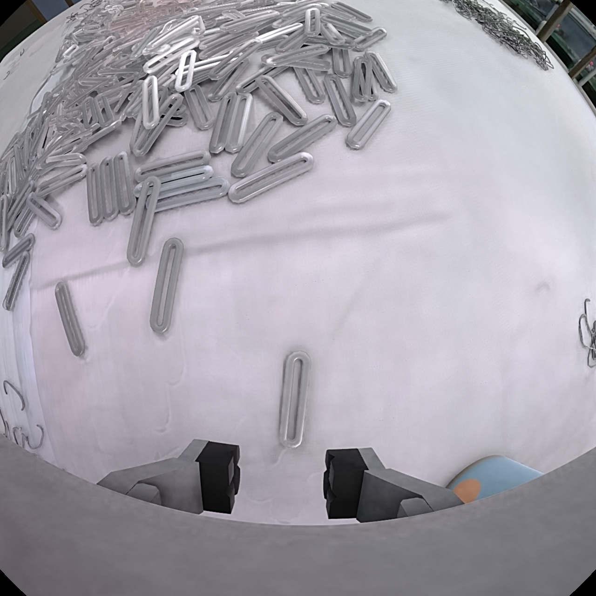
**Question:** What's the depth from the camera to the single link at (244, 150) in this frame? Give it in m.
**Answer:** roughly 0.163 metres

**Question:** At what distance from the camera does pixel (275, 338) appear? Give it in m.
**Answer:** roughly 0.156 metres

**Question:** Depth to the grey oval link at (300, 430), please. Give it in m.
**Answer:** roughly 0.147 metres

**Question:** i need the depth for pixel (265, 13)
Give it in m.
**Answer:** roughly 0.161 metres

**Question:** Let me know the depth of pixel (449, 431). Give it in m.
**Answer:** roughly 0.150 metres

